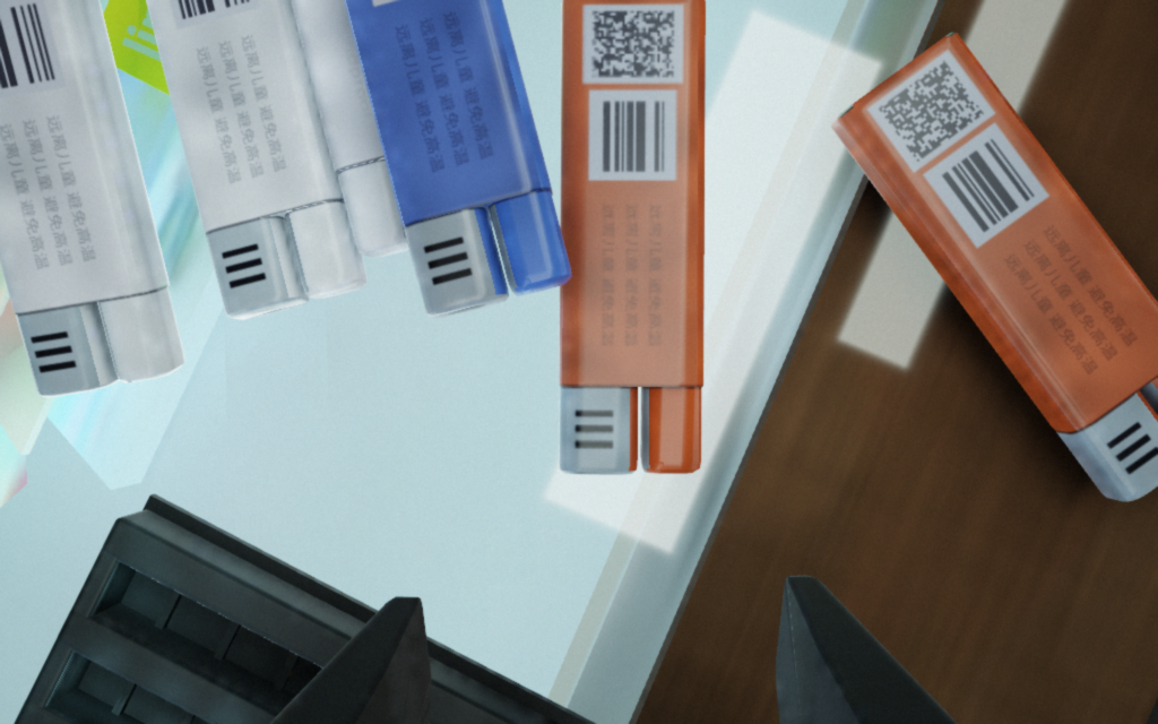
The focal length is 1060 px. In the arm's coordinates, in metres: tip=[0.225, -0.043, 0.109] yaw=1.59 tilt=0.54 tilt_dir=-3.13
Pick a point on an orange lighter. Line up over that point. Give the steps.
Orange lighter: pixel (620, 238)
Going straight down, the gripper lands at: (605, 519)
Gap right in the image ≈ 0.002 m
Gap up in the image ≈ 0.050 m
Image right, in the arm's axes = (cos(yaw), sin(yaw)) = (cos(1.59), sin(1.59)) = (-0.019, 1.000)
Image up, in the arm's axes = (-sin(yaw), cos(yaw)) = (-1.000, -0.019)
Move = gap right × image right + gap up × image up = 0.002 × (-0.019, 1.000) + 0.050 × (-1.000, -0.019) = (-0.050, 0.001) m
Goal = tip + move = (0.225, -0.043) + (-0.050, 0.001) = (0.175, -0.042) m
Distance to move = √((-0.050)² + 0.001²) = 0.050 m
Lined up before moving (within 0.02 m)? 0.050 ≥ 0.02, so no
